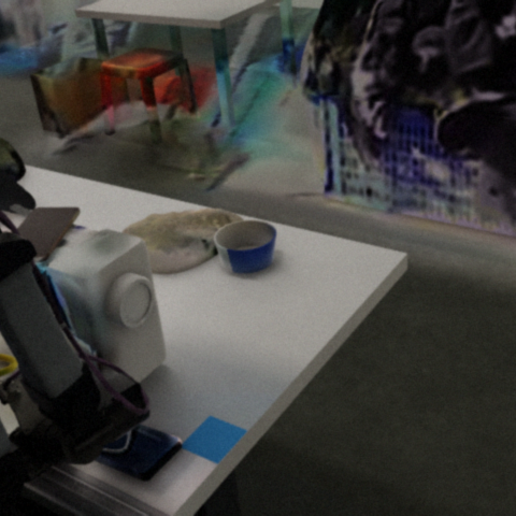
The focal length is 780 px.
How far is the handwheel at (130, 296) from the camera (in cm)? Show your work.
Physical size ≈ 7.5 cm
Opposite edges: (121, 326), (138, 275)
Size in the image = √((138 - 121)² + (326 - 275)²) = 54 px
Distance = focal length · physical size / size in the image = 780 · 7.5 / 54 = 108.3 cm
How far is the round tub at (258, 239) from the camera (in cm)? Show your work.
Physical size ≈ 11.0 cm
Opposite edges: (216, 247), (274, 247)
Size in the image = 274 - 216 = 58 px
Distance = focal length · physical size / size in the image = 780 · 11.0 / 58 = 147.9 cm
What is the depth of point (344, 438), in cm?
211.4
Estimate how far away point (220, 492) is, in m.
1.233
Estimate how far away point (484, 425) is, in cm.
210.9
